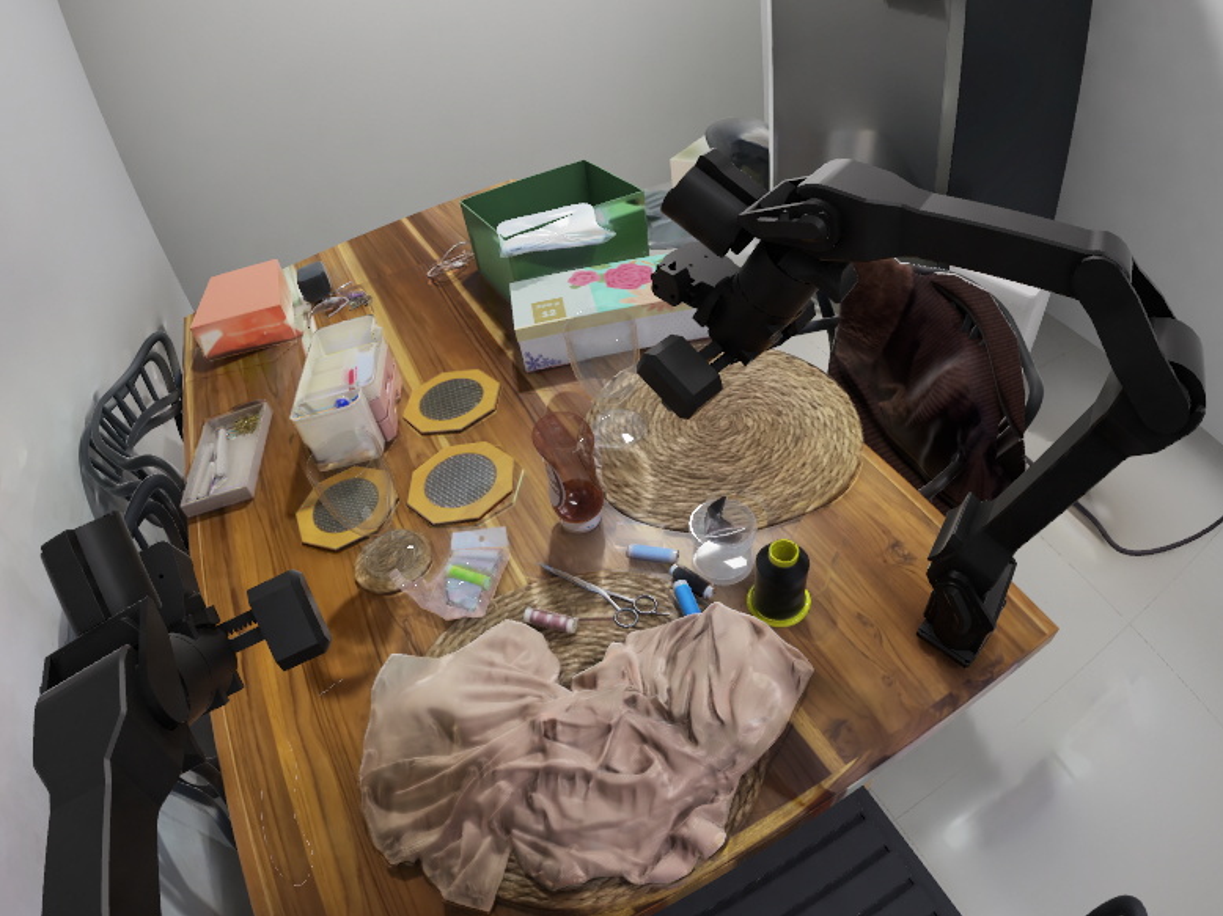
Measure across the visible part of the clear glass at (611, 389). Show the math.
Actual size ≈ 17.6 cm
Endpoints: (594, 306), (624, 446)
Size in the image = √((624 − 594)² + (446 − 306)²) = 143 px
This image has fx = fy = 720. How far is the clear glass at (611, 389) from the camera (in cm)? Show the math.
Distance = focal length × actual size ÷ size in the image = 720 × 17.6 ÷ 143 = 88.6 cm
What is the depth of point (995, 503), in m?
0.544
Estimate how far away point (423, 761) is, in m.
0.610
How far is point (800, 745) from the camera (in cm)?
62.8
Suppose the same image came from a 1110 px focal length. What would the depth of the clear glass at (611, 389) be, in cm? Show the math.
Distance = focal length × actual size ÷ size in the image = 1110 × 17.6 ÷ 143 = 136.6 cm
